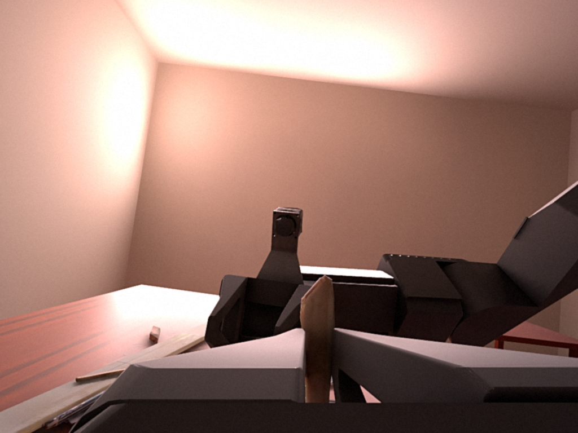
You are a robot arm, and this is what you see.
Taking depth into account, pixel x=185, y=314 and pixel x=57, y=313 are 28.4 cm apart.
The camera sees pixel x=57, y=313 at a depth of 71.9 cm.
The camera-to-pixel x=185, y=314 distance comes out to 83.2 cm.
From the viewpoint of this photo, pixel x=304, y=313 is 9.6 cm away.
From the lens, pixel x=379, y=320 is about 40.3 cm away.
